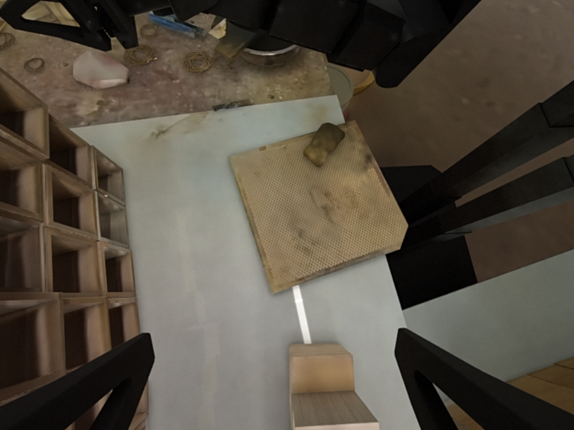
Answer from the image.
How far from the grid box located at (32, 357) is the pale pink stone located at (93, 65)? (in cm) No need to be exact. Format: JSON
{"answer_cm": 63}

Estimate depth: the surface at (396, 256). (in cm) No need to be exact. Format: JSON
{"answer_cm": 93}

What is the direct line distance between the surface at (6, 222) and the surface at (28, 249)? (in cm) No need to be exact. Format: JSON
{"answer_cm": 4}

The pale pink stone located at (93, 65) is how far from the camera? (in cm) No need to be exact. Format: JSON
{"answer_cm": 59}

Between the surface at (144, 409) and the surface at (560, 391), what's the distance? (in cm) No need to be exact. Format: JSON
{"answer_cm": 86}

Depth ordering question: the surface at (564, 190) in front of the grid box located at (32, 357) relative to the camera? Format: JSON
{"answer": false}

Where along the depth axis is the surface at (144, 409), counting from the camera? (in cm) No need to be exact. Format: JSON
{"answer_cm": 39}

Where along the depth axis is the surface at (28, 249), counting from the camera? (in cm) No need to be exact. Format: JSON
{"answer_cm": 29}

